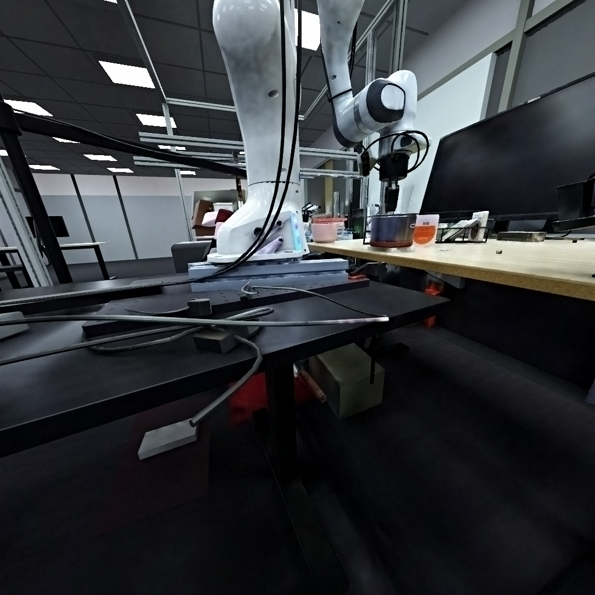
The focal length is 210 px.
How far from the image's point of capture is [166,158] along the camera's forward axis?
0.668m

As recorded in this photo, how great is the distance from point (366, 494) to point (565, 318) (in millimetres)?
1338

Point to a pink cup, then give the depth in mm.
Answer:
(322,233), 975 mm

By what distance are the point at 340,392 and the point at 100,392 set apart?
87.8 cm

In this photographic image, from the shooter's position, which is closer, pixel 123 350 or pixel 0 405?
pixel 0 405

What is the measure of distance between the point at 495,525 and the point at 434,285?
148.5 centimetres

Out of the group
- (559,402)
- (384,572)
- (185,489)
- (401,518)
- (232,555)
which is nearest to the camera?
(384,572)

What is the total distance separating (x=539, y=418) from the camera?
0.915m

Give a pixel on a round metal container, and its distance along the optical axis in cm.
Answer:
[395, 228], 55.0 cm

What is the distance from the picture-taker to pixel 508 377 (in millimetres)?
1162

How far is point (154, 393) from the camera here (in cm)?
16.6

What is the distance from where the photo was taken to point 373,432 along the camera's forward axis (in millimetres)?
888

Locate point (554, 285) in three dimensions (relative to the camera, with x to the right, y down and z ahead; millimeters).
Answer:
(334, -16, 274)

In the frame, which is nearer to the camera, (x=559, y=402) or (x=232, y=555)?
(x=232, y=555)

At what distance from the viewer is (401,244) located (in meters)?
0.562

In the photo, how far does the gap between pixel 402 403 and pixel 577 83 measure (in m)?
1.312

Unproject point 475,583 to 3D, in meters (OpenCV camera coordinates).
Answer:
(0.427, 0.686, 0.506)

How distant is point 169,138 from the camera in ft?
3.463

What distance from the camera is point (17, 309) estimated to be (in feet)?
0.973
